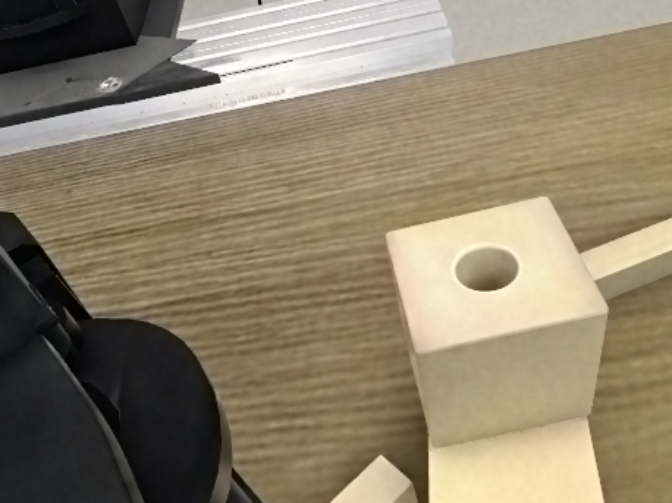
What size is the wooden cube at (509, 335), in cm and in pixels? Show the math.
Real size ~ 4.0 cm
Endpoints: (481, 211), (530, 427)
Size in the image = sqrt((530 - 481)**2 + (427 - 211)**2) = 221 px
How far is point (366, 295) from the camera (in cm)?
18.9
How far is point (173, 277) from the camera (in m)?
0.208
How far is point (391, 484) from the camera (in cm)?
13.6
